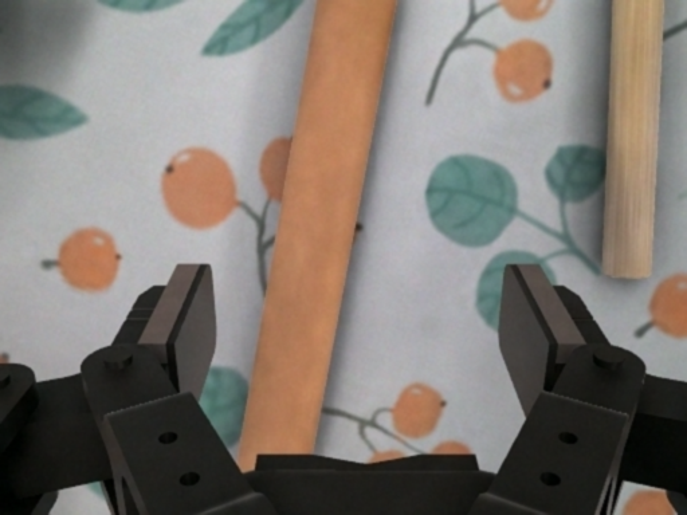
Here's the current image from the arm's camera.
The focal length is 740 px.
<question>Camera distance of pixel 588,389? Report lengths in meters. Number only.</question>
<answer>0.116</answer>
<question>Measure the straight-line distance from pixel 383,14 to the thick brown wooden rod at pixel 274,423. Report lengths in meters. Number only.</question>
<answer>0.144</answer>
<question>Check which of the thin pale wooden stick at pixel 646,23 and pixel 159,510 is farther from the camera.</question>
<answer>thin pale wooden stick at pixel 646,23</answer>
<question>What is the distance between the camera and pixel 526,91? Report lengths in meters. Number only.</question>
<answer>0.273</answer>
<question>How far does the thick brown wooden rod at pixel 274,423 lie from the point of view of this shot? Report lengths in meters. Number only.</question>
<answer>0.259</answer>
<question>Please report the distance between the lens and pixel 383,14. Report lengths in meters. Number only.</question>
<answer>0.245</answer>
